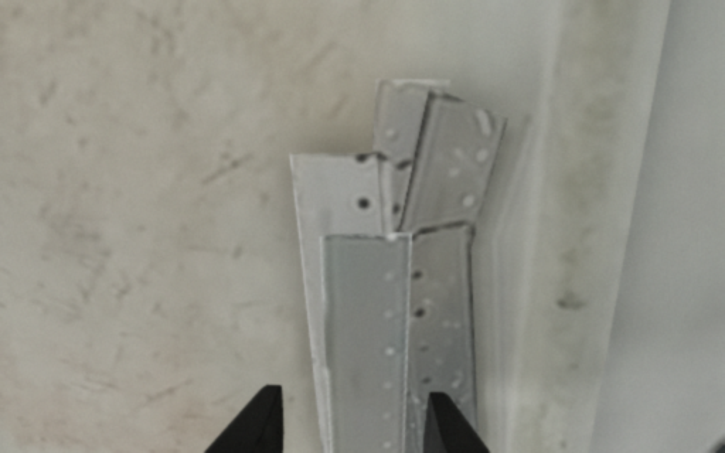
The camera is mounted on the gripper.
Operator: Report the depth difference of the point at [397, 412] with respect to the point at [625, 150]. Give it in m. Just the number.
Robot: 0.02
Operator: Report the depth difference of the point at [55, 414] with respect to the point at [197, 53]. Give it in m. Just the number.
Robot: 0.04
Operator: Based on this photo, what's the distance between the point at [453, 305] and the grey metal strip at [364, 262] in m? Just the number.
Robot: 0.02
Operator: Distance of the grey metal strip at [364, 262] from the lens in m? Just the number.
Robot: 0.10
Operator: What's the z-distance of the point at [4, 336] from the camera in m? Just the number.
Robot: 0.12
